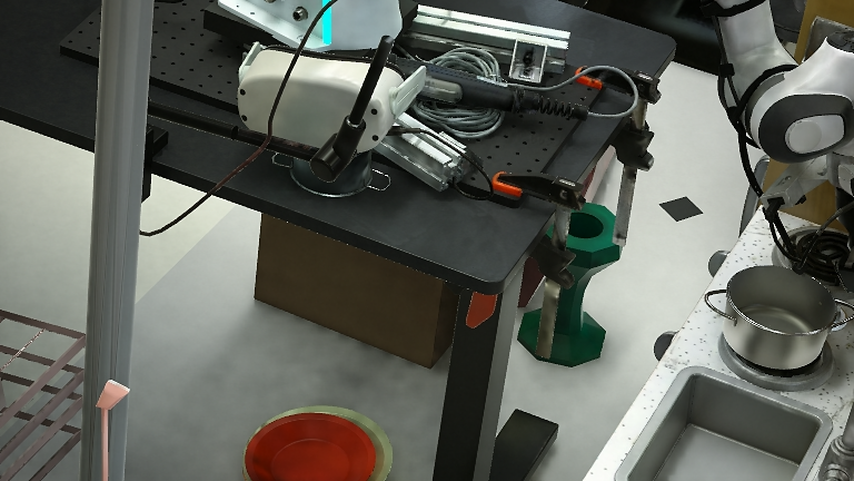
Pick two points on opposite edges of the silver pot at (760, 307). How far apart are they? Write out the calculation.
True size ≈ 13.5 cm
Edges: (737, 272), (819, 352)
Apparent size = sqrt((819 - 737)^2 + (352 - 272)^2) = 115 px
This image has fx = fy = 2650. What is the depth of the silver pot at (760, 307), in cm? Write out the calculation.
Distance = focal length * true size / apparent size = 2650 * 13.5 / 115 = 311.1 cm
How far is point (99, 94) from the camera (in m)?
1.595
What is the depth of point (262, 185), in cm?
301.4
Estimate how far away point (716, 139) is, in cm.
447.8
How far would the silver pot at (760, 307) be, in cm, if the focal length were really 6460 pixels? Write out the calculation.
Distance = focal length * true size / apparent size = 6460 * 13.5 / 115 = 758.3 cm
